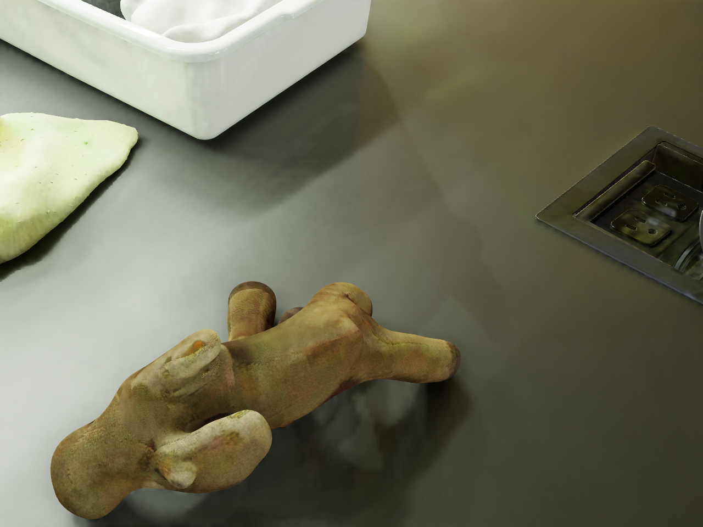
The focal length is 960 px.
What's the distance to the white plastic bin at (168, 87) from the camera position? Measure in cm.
Around 74.4cm.
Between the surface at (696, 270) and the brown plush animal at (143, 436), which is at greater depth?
The surface at (696, 270), I'd say.
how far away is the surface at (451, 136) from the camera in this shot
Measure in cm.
The depth is 79.7cm.
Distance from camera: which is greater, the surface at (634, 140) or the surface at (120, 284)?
I'd go with the surface at (634, 140).
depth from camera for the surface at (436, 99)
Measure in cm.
That's 83.6cm.
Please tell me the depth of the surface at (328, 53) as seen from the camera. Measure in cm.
I'd say 85.3cm.
